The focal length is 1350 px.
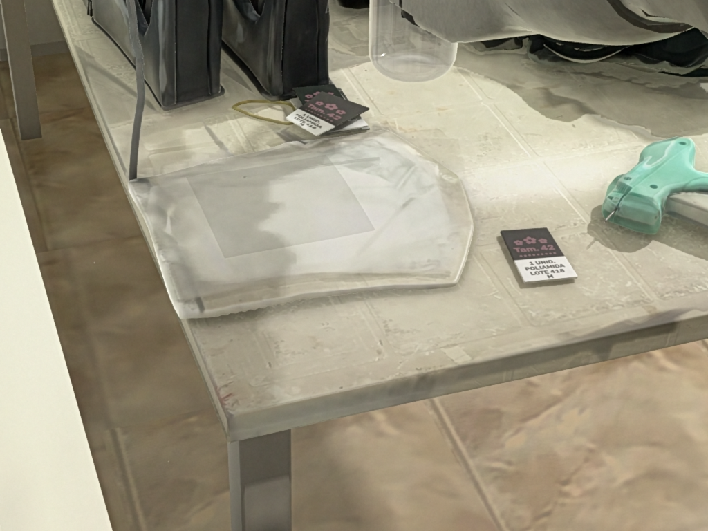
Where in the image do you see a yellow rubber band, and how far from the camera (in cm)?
(290, 123), 119.0 cm

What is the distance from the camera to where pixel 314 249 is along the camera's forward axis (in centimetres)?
102.0

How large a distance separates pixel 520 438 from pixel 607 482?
5.63 inches

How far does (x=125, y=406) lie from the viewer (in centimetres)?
200.6

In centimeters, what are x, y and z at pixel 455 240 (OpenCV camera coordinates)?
(7.9, -1.9, 104.1)

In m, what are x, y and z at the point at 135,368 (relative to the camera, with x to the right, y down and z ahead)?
(-0.336, 0.158, 2.077)

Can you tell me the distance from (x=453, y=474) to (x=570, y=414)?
224 mm

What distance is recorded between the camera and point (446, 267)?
3.334ft

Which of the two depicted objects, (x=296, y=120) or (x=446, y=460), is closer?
(x=296, y=120)

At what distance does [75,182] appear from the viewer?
2.49 meters

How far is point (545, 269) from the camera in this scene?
1.02m

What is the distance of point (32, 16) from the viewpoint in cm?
280.0

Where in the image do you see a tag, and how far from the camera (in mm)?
(321, 115), 1170 mm

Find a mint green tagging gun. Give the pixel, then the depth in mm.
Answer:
[676, 190], 1073 mm

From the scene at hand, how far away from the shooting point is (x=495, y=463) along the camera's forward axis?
1.93m

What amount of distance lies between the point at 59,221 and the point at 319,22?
4.243 feet

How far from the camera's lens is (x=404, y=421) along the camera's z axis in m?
2.00

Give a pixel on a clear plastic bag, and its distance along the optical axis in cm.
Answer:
[232,216], 104.9 cm

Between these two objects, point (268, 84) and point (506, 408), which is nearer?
point (268, 84)

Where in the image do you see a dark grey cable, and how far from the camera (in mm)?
(140, 74), 1048 mm

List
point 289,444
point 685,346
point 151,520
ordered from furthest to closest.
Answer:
1. point 685,346
2. point 151,520
3. point 289,444

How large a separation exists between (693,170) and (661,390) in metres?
1.03
